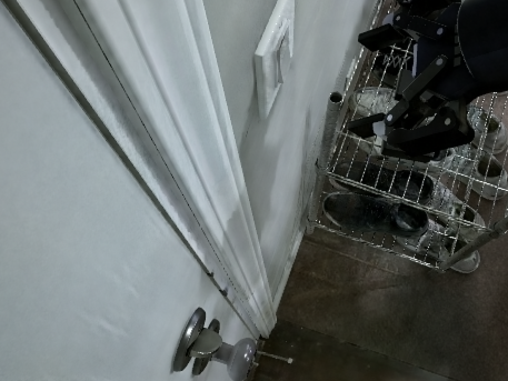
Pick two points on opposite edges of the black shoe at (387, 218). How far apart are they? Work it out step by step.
Real size ≈ 28.7 cm
Opposite edges: (322, 205), (429, 227)
Size in the image = √((429 − 322)² + (227 − 205)²) = 109 px
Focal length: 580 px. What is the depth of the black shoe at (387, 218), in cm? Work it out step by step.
Depth = focal length × real size ÷ size in the image = 580 × 28.7 ÷ 109 = 152.7 cm
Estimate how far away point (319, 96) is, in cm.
106.4
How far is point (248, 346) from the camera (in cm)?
69.5
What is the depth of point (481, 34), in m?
0.389
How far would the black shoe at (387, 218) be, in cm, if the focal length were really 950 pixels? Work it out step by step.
Depth = focal length × real size ÷ size in the image = 950 × 28.7 ÷ 109 = 250.1 cm
